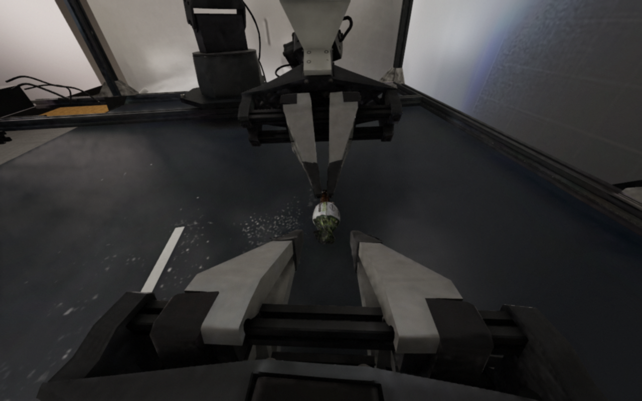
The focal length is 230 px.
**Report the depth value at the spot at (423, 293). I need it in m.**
0.075 m

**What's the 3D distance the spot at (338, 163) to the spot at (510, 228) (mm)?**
173 mm

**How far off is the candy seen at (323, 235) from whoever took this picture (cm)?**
16.4 cm

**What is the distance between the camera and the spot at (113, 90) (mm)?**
581 mm

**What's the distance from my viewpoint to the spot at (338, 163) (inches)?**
7.6 in

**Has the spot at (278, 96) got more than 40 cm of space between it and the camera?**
No

